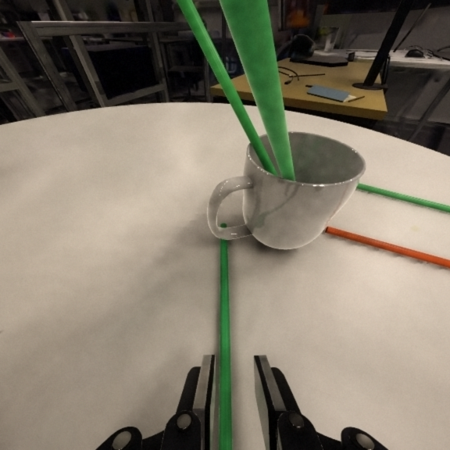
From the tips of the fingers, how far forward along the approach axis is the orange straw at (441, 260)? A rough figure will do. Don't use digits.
seven centimetres
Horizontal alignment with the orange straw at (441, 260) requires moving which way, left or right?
right
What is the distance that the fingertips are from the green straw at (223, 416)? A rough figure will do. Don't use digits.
three centimetres
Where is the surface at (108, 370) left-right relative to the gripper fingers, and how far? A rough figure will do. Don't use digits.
nine centimetres to the left
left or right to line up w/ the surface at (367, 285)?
right
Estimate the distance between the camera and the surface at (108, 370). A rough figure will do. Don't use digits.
thirteen centimetres
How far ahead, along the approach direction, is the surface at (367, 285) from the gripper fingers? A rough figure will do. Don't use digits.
six centimetres
